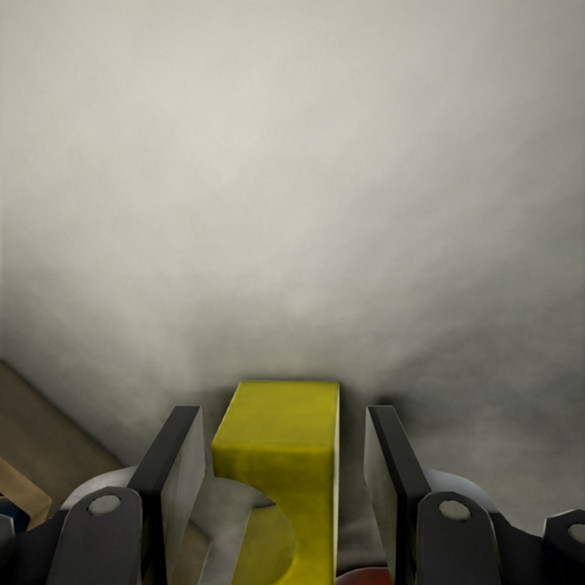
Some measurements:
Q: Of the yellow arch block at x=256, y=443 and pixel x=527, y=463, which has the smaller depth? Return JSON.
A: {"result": "yellow arch block at x=256, y=443"}
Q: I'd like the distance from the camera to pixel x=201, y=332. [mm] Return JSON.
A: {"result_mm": 123}
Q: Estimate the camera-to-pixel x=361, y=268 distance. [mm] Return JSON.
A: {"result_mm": 112}
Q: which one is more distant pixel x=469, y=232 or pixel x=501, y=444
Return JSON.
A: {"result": "pixel x=501, y=444"}
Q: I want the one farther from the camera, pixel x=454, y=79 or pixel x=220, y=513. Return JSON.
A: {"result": "pixel x=220, y=513"}
